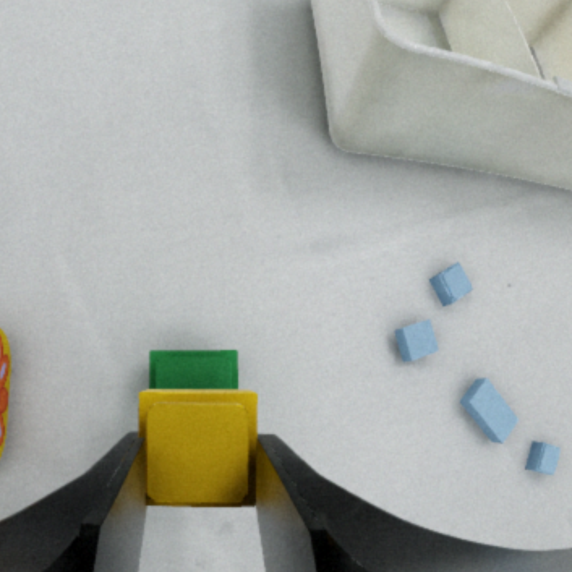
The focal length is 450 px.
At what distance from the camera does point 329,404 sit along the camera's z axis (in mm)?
202

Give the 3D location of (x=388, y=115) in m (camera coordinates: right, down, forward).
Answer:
(0.049, -0.077, 0.194)

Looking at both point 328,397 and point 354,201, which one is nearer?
point 328,397

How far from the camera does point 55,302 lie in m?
0.186

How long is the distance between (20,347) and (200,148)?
0.132 meters

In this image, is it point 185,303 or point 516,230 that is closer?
point 185,303

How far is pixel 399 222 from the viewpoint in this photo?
23.0cm

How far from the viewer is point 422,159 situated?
23.7 centimetres

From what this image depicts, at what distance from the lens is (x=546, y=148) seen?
0.212 meters

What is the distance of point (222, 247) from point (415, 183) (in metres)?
0.113

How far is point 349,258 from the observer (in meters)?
0.219

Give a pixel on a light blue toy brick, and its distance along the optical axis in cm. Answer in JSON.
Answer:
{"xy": [483, 409], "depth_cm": 20.5}

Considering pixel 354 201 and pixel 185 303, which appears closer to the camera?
pixel 185 303

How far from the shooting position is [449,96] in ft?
0.575

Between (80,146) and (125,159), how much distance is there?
26mm

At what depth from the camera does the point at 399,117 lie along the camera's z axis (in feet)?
0.640

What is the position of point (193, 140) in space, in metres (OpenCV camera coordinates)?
(-0.045, -0.075, 0.217)

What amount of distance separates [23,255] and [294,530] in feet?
0.593
